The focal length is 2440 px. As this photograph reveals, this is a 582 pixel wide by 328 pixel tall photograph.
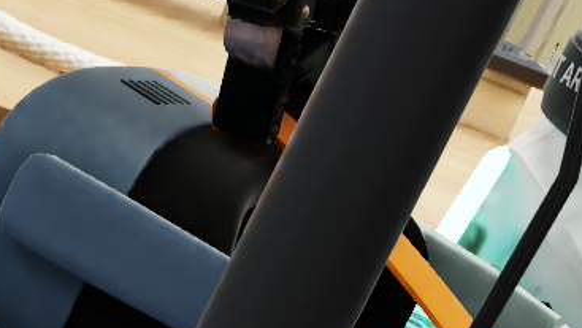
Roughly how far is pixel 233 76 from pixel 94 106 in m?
0.049

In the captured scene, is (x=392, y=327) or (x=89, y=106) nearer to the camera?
(x=89, y=106)

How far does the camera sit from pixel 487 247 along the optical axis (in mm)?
990

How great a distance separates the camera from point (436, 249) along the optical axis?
85.8cm

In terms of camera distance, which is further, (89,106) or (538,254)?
(538,254)

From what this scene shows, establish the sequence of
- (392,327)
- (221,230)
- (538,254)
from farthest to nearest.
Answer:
1. (538,254)
2. (392,327)
3. (221,230)

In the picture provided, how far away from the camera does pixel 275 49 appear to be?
779mm

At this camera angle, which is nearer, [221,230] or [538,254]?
[221,230]

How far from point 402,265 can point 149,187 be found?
0.283 feet

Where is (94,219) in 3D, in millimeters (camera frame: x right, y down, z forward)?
(-59, 17, 734)

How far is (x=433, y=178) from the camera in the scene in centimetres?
153.6

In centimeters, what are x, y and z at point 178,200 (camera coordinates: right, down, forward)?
(-3.4, 1.1, 74.5)

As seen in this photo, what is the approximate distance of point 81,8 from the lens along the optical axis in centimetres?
152.1

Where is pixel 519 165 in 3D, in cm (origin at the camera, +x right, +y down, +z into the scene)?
(9.2, 0.1, 98.7)

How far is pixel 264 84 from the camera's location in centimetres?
78.4

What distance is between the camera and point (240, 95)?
789 mm

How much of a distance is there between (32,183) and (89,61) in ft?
2.021

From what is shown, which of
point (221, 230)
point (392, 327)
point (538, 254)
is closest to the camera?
point (221, 230)

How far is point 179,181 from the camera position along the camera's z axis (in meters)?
0.752

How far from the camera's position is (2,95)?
49.54 inches

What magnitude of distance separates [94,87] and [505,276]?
0.259m

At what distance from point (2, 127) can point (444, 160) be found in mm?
855

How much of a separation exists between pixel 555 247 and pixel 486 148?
738 millimetres
